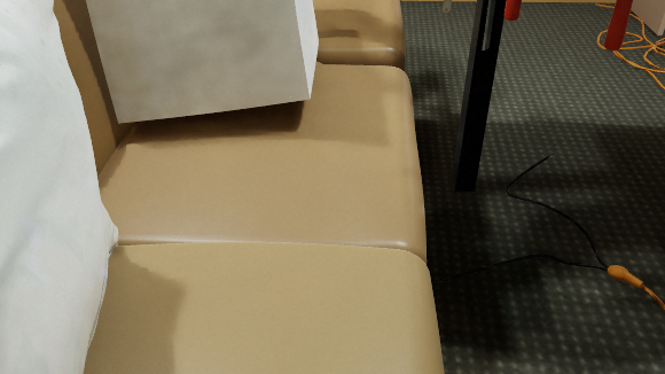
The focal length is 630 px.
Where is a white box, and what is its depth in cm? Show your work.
Pixel: (250, 57)
Edge pixels: (97, 44), (312, 2)
Size in the image = sqrt((312 - 97)^2 + (44 - 2)^2) = 219 px
Actual size: about 36.6 cm
Depth = focal length * actual size / size in the image = 630 * 36.6 / 219 = 105.3 cm
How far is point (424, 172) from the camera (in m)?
1.751
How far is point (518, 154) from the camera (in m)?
1.814
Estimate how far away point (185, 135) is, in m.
1.030
